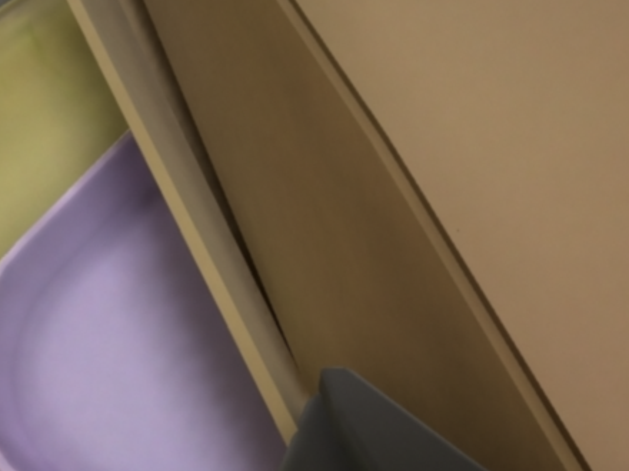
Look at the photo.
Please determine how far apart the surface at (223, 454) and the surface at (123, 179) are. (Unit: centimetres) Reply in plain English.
distance from the surface at (223, 454) to the surface at (123, 179) is roughly 5.8 cm
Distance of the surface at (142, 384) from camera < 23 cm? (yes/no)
Yes.
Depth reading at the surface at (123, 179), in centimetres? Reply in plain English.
From where the picture was taken, the surface at (123, 179) is about 18.5 cm away.
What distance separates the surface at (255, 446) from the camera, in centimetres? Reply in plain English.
Judging by eye, the surface at (255, 446) is 16.3 cm from the camera.
